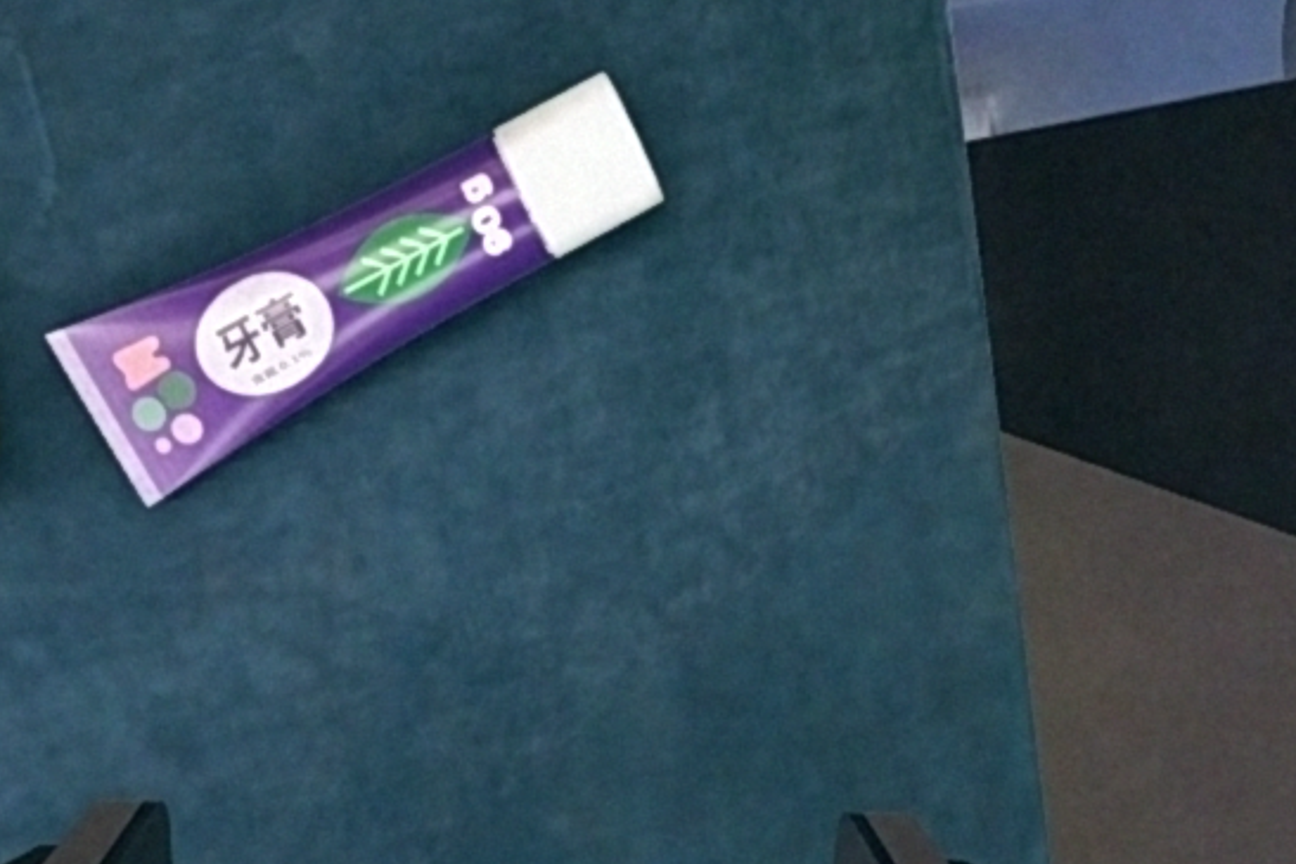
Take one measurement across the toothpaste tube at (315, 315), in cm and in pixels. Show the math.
Real span ≈ 12.9 cm
Edges: (97, 421), (527, 214)
Span in pixels = √((527 - 97)² + (421 - 214)²) = 477 px
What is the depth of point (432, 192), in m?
0.352
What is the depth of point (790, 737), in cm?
42.6
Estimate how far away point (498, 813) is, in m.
0.429
